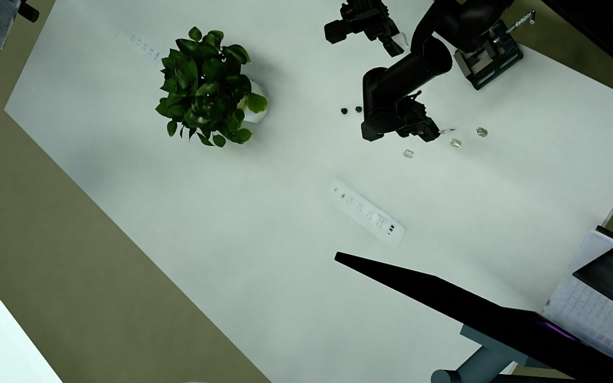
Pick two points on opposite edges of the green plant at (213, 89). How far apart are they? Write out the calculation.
Physical size ≈ 35.4 cm
Edge pixels: (206, 145), (221, 31)
Size in pixels = √((221 − 206)² + (145 − 31)²) = 115 px
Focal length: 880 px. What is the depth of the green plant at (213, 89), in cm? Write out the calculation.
Distance = focal length × physical size / size in pixels = 880 × 35.4 / 115 = 270.9 cm
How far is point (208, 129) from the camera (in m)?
2.68
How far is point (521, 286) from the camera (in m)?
2.17
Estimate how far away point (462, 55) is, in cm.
234.5
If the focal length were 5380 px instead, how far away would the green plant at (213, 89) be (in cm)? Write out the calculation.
Distance = focal length × physical size / size in pixels = 5380 × 35.4 / 115 = 1656.1 cm
